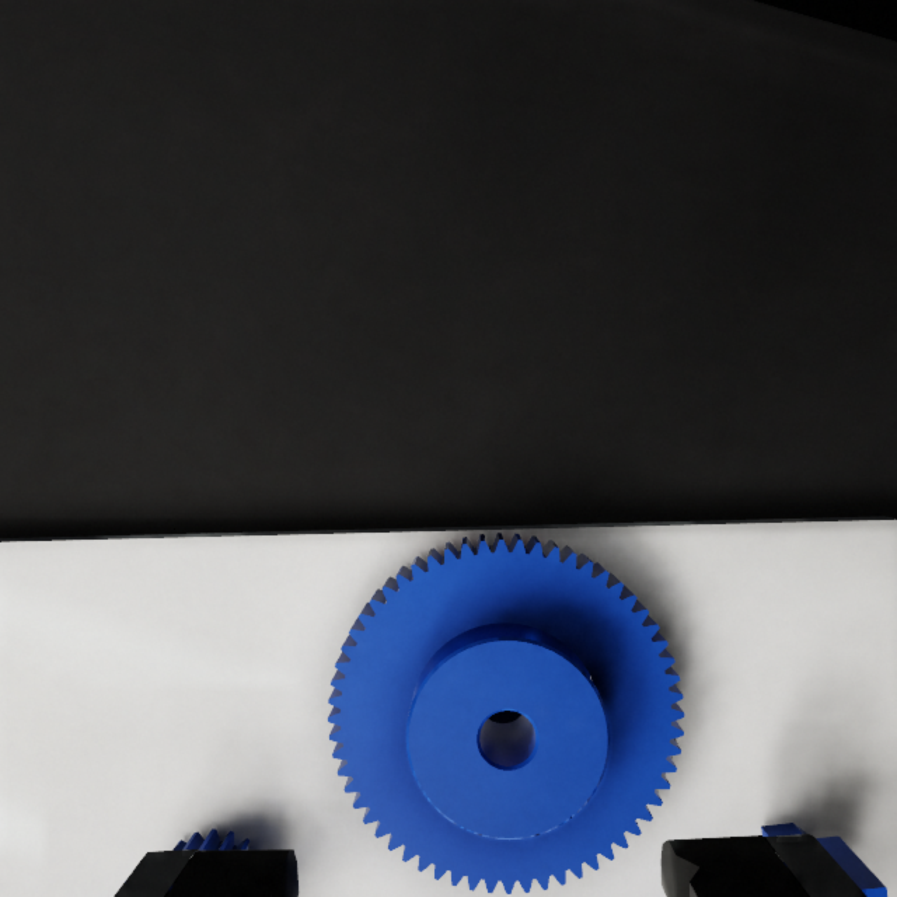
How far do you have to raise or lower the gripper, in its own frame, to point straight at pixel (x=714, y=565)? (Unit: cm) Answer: Up by 2.5 centimetres
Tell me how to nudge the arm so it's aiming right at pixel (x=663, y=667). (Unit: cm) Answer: Right by 3.3 centimetres, up by 0.9 centimetres
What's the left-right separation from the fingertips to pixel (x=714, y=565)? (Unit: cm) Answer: Right by 4.5 centimetres
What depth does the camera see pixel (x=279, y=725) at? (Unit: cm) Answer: 15.3 centimetres
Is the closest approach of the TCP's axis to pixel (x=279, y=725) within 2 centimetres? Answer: No
